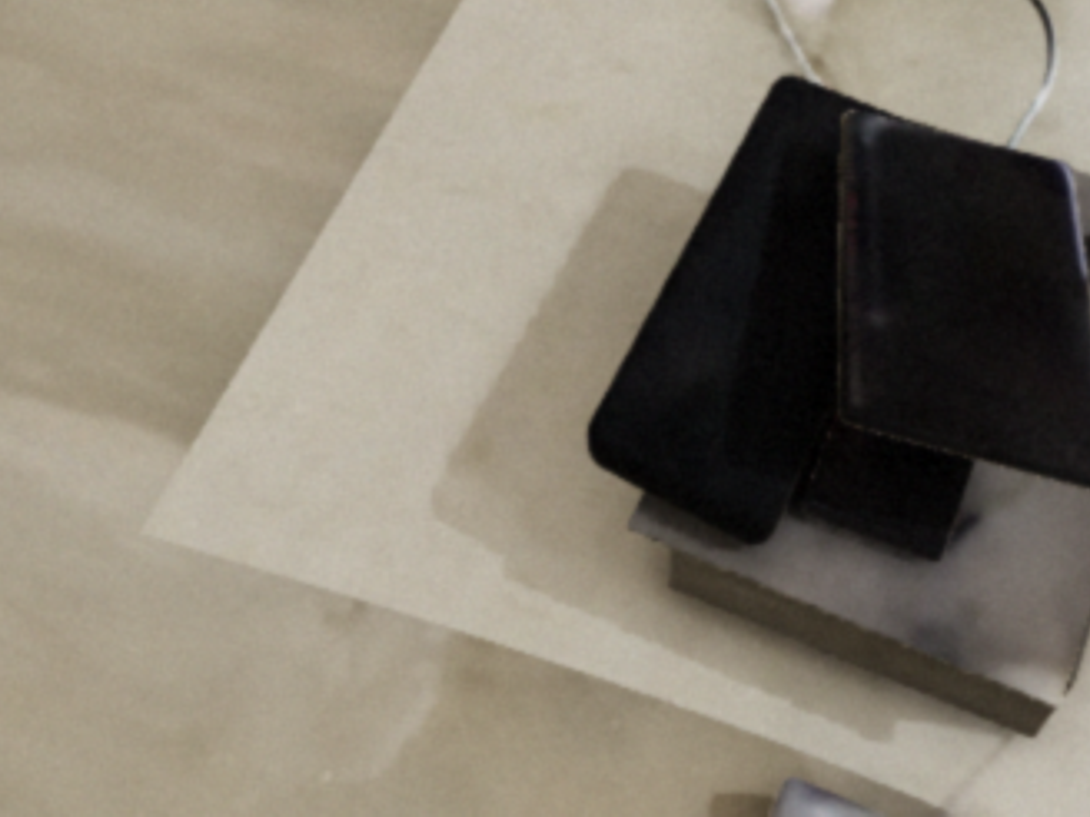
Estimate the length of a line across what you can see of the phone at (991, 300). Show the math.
Real size ≈ 8.9 cm
Opposite edges: (838, 300), (1089, 300)
Size in pixels = 1089 − 838 = 251 px
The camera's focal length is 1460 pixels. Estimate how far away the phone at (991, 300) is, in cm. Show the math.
Distance from the camera = focal length × real size ÷ size in pixels = 1460 × 8.9 ÷ 251 = 51.8 cm
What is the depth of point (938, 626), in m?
0.500
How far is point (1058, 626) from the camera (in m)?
0.497
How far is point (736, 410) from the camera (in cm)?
52.3
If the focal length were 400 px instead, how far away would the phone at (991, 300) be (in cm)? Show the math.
Distance from the camera = focal length × real size ÷ size in pixels = 400 × 8.9 ÷ 251 = 14.2 cm
